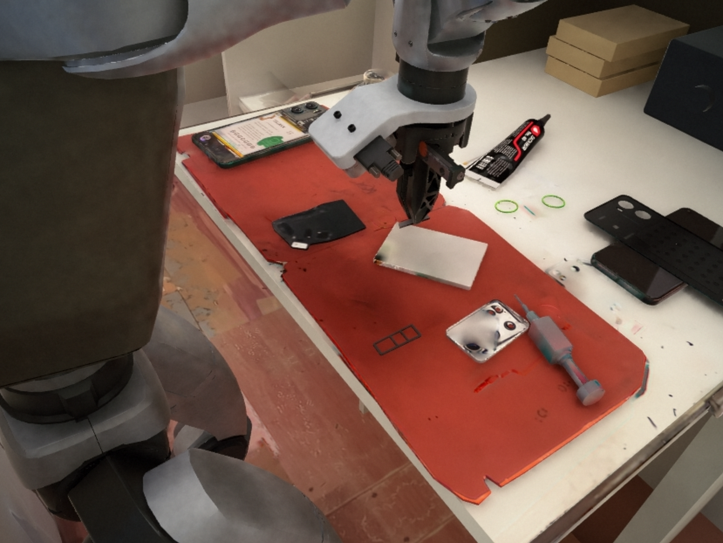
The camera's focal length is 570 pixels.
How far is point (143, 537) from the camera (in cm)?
40.4
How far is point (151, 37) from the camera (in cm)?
17.3
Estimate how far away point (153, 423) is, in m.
0.45
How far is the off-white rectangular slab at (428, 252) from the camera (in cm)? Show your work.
Physical size ≈ 8.8 cm
Endpoints: (384, 240), (478, 267)
Size in pixels = √((478 - 384)² + (267 - 240)²) = 98 px
Depth = focal length · physical size / size in pixels = 570 · 8.8 / 98 = 51.2 cm
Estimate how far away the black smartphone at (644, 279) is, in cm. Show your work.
Physical size ≈ 7.4 cm
Endpoints: (598, 250), (670, 296)
Size in pixels = √((670 - 598)² + (296 - 250)²) = 85 px
Depth = focal length · physical size / size in pixels = 570 · 7.4 / 85 = 49.6 cm
